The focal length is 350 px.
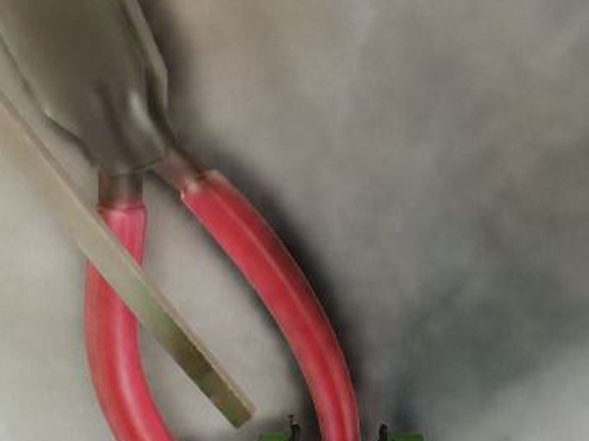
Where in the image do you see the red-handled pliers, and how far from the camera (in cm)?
(110, 46), 5.7 cm

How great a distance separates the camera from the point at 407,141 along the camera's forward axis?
2.33 inches

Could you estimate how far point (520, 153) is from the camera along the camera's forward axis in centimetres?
5.6

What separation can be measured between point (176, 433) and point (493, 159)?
0.291 feet

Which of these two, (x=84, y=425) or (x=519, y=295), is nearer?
(x=519, y=295)

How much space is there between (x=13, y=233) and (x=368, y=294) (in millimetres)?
69

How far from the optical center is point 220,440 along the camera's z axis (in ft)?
0.272

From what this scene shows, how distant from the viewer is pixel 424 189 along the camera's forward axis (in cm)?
6.1

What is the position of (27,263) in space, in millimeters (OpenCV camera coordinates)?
(-50, 8, 79)

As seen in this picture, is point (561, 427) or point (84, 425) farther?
point (84, 425)

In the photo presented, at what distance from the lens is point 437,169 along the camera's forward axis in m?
0.059

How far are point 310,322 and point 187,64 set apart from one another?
0.163ft

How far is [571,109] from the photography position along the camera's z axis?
2.06 inches

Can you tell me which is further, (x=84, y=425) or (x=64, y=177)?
(x=84, y=425)

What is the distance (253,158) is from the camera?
0.215 feet

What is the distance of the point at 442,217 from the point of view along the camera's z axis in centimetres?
6.1

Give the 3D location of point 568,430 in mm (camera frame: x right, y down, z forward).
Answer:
(61, 47, 67)
